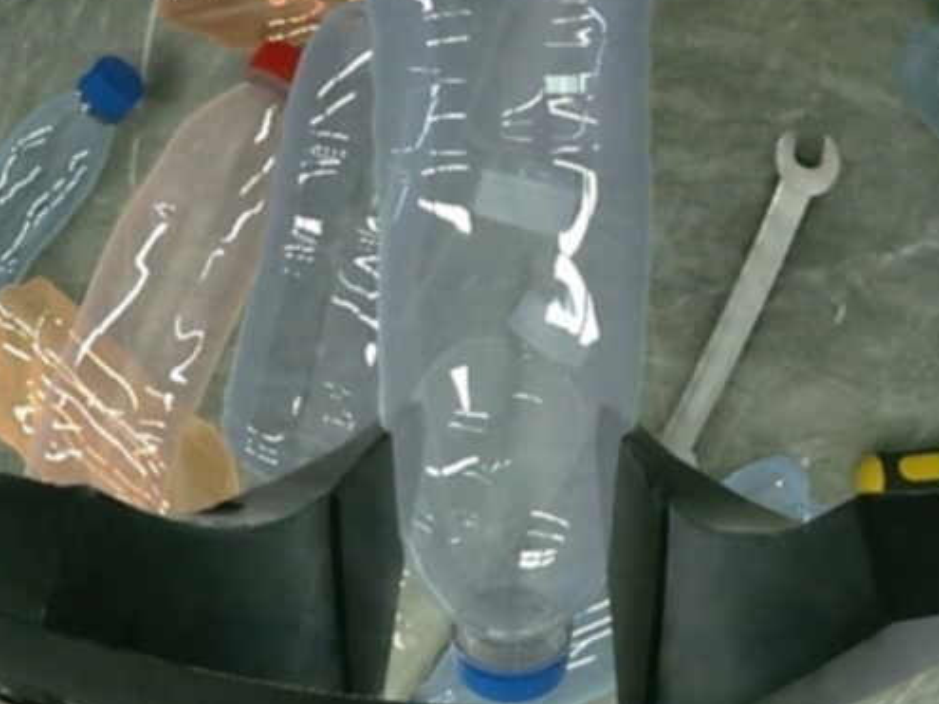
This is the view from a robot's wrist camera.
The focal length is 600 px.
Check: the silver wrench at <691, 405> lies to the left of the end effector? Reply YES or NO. NO
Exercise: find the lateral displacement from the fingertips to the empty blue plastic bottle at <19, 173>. Left by 0.23 metres
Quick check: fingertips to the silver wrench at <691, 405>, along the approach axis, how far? 0.05 metres
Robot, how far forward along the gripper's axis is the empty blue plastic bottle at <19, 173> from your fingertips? 0.11 metres
